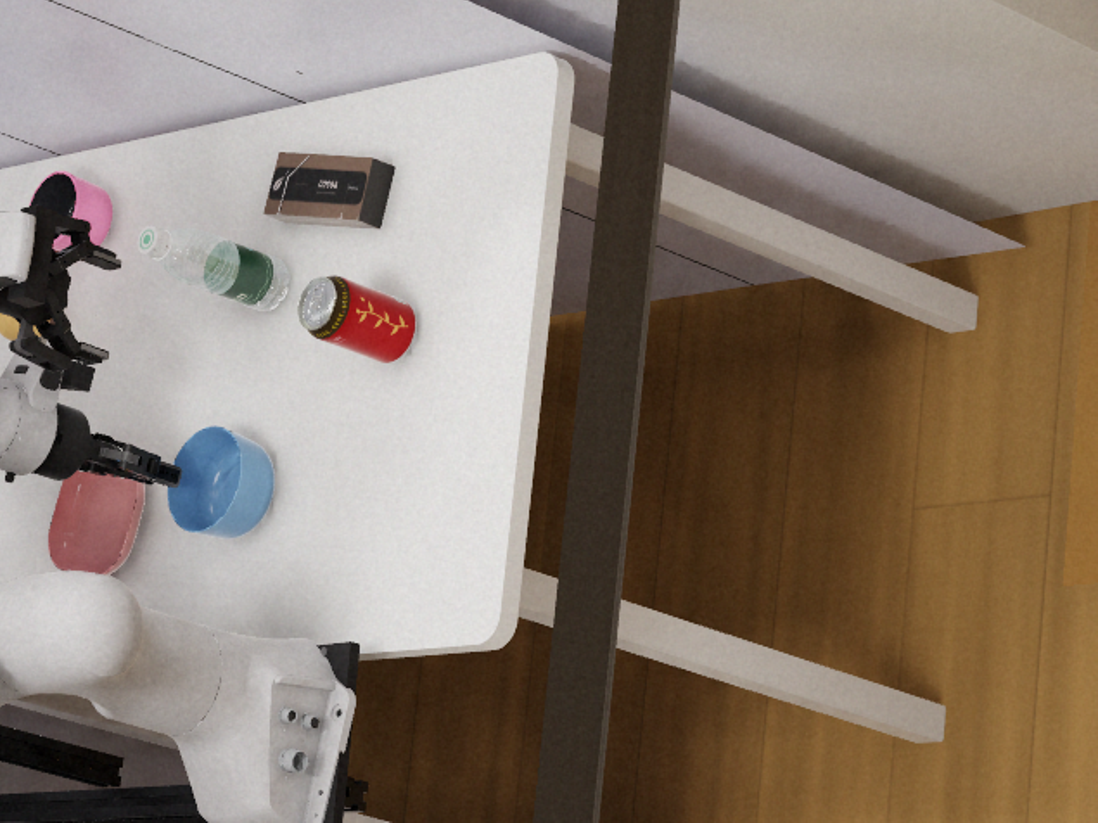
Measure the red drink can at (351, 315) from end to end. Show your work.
Actual size ≈ 12.0 cm
Endpoints: (301, 297), (413, 339)
Size in pixels = sqrt((413 - 301)^2 + (339 - 297)^2) = 120 px
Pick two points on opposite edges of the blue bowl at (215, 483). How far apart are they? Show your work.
Actual size ≈ 10.7 cm
Endpoints: (212, 535), (232, 432)
Size in pixels = sqrt((232 - 212)^2 + (535 - 432)^2) = 105 px
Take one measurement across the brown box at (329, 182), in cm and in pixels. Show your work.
Actual size ≈ 7.3 cm
Endpoints: (327, 226), (331, 155)
Size in pixels = sqrt((331 - 327)^2 + (226 - 155)^2) = 71 px
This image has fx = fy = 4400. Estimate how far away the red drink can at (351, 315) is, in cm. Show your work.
Distance = focal length * actual size / size in pixels = 4400 * 12.0 / 120 = 440.0 cm
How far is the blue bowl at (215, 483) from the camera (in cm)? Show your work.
Distance = focal length * actual size / size in pixels = 4400 * 10.7 / 105 = 448.4 cm
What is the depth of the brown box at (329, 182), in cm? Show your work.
Distance = focal length * actual size / size in pixels = 4400 * 7.3 / 71 = 452.4 cm
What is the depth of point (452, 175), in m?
4.407
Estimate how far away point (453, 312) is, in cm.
435.0
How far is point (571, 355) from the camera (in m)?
5.298
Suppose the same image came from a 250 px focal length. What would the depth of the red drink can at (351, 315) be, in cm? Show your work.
Distance = focal length * actual size / size in pixels = 250 * 12.0 / 120 = 25.0 cm
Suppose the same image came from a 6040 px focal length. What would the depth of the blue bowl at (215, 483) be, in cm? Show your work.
Distance = focal length * actual size / size in pixels = 6040 * 10.7 / 105 = 615.5 cm
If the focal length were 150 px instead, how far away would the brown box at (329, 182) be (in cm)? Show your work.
Distance = focal length * actual size / size in pixels = 150 * 7.3 / 71 = 15.4 cm
